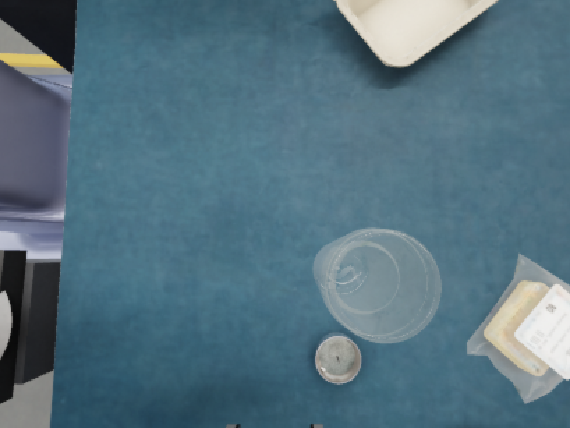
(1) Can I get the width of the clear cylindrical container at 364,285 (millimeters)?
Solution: 64 millimetres
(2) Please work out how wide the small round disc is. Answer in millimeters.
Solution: 51 millimetres
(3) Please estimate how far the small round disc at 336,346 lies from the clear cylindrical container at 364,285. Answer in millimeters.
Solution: 79 millimetres
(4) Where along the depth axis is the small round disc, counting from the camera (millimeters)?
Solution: 313 millimetres
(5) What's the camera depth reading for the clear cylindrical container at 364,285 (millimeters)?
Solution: 301 millimetres
